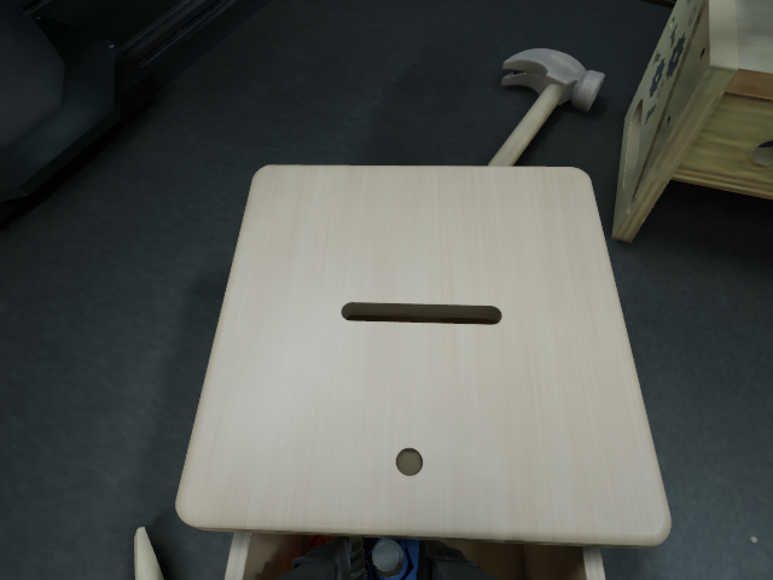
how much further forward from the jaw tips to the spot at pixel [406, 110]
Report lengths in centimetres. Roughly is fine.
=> 20
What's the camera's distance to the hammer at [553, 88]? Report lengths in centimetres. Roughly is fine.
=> 37
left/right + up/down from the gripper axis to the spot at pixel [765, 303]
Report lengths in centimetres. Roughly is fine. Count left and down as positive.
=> [-23, -9]
